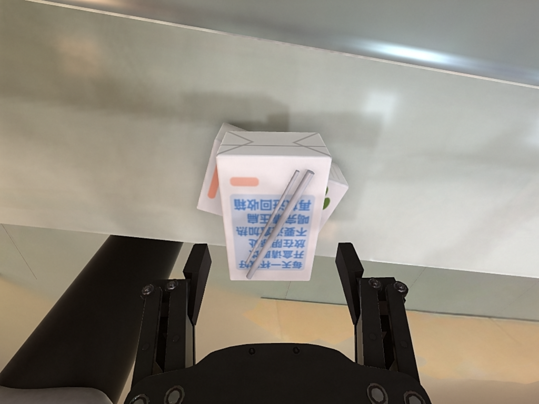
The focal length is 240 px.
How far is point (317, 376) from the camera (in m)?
0.075
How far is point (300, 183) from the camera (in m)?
0.132
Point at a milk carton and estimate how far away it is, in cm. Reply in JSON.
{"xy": [279, 172], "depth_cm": 13.1}
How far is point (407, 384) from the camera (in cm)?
7.2
